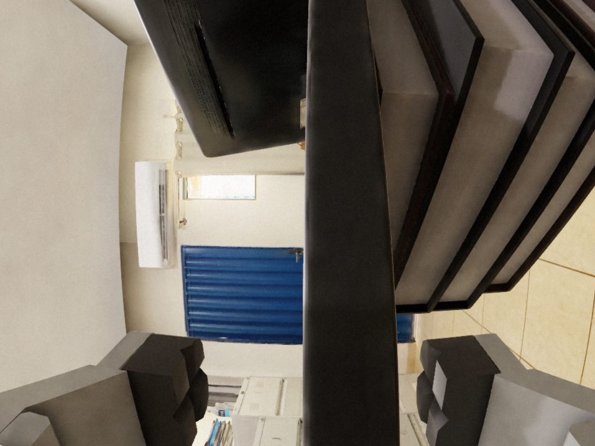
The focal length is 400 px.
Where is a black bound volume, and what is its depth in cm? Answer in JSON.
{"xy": [332, 268], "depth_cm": 9.0}
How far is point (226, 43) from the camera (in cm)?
52.9
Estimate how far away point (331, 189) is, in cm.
9.8
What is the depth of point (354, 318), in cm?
8.5
